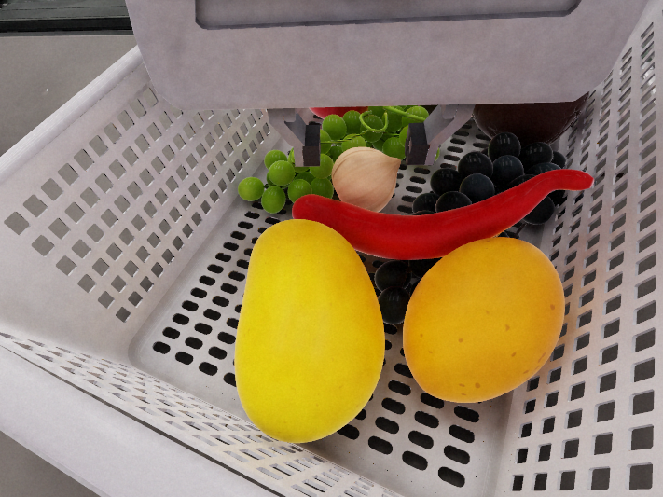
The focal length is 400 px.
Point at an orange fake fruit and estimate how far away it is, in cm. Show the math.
Pixel: (502, 311)
Edges: (405, 358), (560, 281)
Apparent size = sqrt((560 - 405)^2 + (358 - 281)^2) = 173 px
True size: about 6.7 cm
Depth = focal length * true size / apparent size = 400 * 6.7 / 173 = 15.5 cm
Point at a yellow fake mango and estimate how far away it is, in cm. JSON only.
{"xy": [289, 347], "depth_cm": 15.2}
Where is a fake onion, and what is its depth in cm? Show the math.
Pixel: (378, 176)
Edges: (333, 167), (395, 187)
Apparent size = sqrt((395 - 333)^2 + (187 - 167)^2) = 65 px
True size: about 3.9 cm
Depth = focal length * true size / apparent size = 400 * 3.9 / 65 = 24.0 cm
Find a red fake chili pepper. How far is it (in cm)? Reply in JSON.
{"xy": [410, 240], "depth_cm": 19.5}
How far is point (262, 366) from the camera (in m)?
0.15
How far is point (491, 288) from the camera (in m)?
0.15
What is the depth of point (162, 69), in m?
0.17
